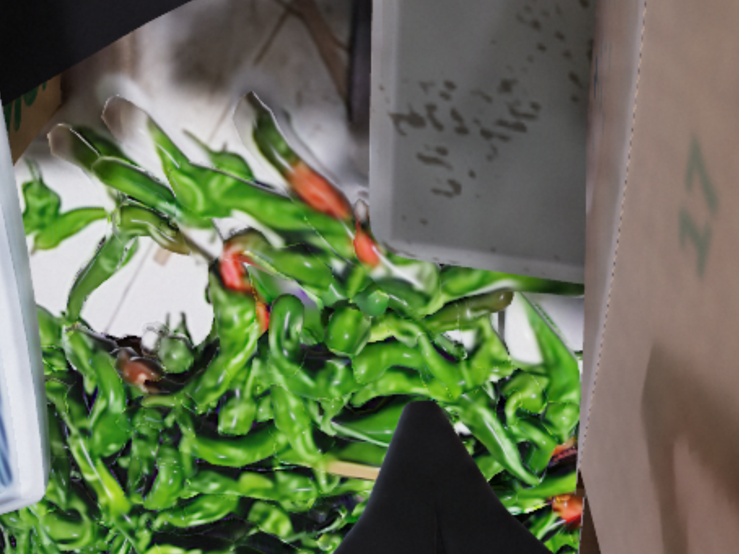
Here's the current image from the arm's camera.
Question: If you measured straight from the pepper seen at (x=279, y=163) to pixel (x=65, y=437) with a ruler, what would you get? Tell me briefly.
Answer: That's roughly 33.2cm.

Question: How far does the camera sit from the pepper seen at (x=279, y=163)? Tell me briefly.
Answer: Somewhere near 48.0cm.

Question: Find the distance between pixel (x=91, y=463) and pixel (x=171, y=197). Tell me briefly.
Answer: About 26.3cm, straight-line.

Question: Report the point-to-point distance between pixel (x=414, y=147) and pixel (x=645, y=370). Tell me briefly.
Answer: Estimated: 25.4cm.

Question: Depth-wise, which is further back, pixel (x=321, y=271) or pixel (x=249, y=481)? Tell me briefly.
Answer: Looks like pixel (x=249, y=481).

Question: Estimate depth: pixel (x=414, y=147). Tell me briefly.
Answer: 36.0cm from the camera.

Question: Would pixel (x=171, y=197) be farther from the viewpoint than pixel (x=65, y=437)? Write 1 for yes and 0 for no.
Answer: 0

